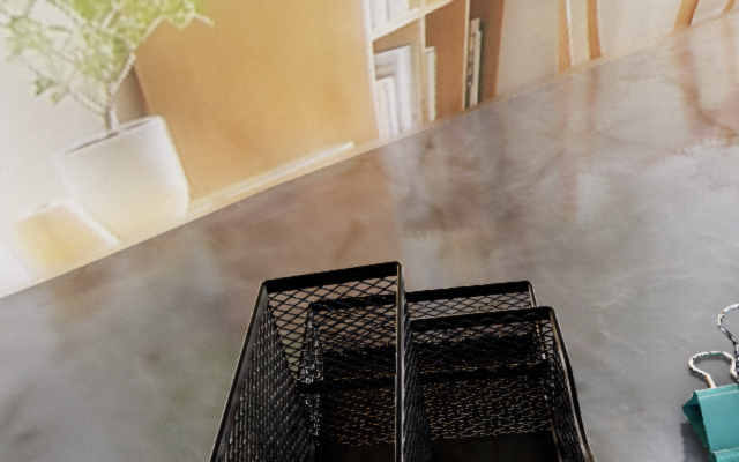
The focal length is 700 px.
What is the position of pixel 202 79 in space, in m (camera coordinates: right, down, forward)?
(-0.108, -0.099, 0.457)

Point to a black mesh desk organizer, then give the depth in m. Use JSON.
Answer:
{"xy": [412, 401], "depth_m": 0.228}

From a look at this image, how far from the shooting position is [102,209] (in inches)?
18.16

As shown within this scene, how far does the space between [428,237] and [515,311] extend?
0.568 ft

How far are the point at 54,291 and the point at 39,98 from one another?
12.0cm

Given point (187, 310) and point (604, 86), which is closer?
point (187, 310)

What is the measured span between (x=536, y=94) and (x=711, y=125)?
0.452 ft

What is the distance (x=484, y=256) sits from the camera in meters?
0.401

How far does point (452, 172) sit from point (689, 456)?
257 mm

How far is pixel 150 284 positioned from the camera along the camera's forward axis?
433 millimetres

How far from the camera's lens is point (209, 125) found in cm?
47.7

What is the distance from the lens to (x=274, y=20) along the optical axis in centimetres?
45.0

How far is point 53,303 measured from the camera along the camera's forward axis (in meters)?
0.434

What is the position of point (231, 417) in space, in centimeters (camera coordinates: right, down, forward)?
(-4.0, 5.4, 20.2)

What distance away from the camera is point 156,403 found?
0.346m

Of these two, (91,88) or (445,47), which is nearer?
(91,88)

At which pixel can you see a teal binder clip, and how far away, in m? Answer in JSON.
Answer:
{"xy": [716, 425], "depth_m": 0.268}

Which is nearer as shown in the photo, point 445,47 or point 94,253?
point 94,253

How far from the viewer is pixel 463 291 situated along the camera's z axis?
12.44 inches
